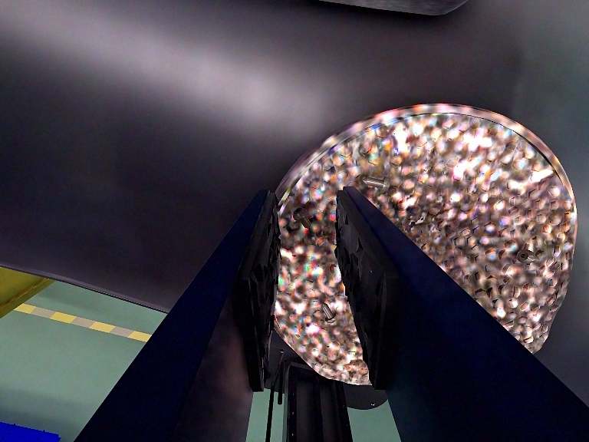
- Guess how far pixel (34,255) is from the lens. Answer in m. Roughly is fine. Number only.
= 0.14
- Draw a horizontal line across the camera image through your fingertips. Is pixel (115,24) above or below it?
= above
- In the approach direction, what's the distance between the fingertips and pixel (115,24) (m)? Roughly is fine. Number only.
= 0.04
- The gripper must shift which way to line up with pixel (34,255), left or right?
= left
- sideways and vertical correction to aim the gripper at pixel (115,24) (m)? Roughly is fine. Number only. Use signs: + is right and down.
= -0.07, -0.07
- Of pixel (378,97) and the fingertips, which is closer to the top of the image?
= pixel (378,97)
